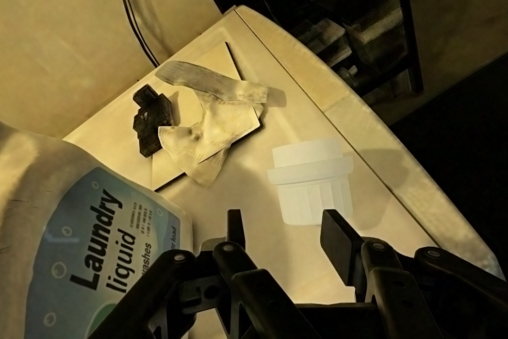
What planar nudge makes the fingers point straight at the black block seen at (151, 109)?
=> Correction is 15.3 centimetres left and 2.9 centimetres up.
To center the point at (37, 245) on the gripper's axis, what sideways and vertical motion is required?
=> Shift 15.0 centimetres left and 2.6 centimetres down.
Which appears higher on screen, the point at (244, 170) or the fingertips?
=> In the photo, the point at (244, 170) appears higher than the fingertips.
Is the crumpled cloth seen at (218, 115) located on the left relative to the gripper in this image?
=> yep
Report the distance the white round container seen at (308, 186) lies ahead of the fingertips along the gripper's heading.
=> I'd say 6.9 centimetres.
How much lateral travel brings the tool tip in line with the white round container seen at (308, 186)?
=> It's 3.6 centimetres right.
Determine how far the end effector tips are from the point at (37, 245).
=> Approximately 15.5 centimetres.
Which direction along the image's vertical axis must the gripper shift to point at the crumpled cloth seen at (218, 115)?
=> Direction: up.
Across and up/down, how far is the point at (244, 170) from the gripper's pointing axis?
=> It's 0.2 centimetres left and 3.1 centimetres down.
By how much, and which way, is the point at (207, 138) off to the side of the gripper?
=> Looks like 5.0 centimetres left.
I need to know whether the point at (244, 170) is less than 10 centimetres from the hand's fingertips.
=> nope
